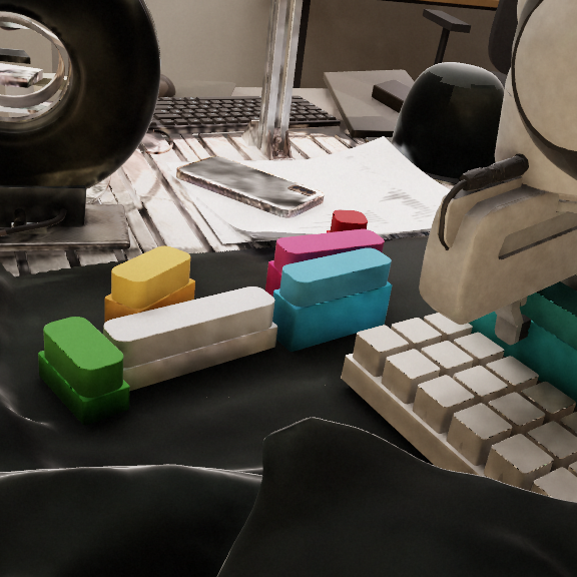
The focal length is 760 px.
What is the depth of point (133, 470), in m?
0.359
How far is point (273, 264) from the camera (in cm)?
60.6
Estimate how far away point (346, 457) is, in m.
0.350
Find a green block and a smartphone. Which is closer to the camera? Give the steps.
Green block: pixel (95, 374), depth ≈ 45.3 cm
Smartphone: pixel (254, 180), depth ≈ 82.9 cm
Comparison: 45.3 < 82.9
Closer: green block
